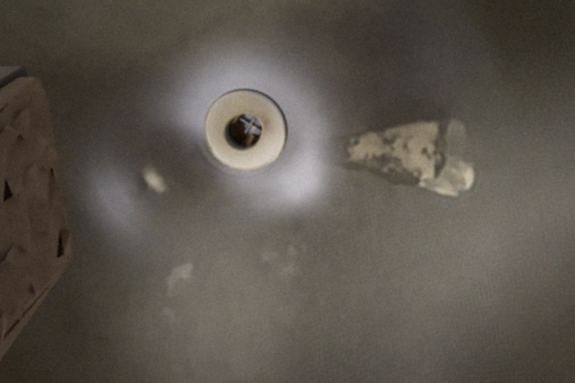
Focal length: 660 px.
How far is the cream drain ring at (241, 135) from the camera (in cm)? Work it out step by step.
Real size ~ 5.8 cm
Edge pixels: (216, 99), (275, 158)
Size in pixels = sqrt((275 - 216)**2 + (158 - 99)**2) = 83 px
Depth = focal length * real size / size in pixels = 660 * 5.8 / 83 = 46.1 cm
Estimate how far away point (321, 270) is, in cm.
46.1
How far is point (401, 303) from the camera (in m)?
0.436
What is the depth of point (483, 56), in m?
0.401
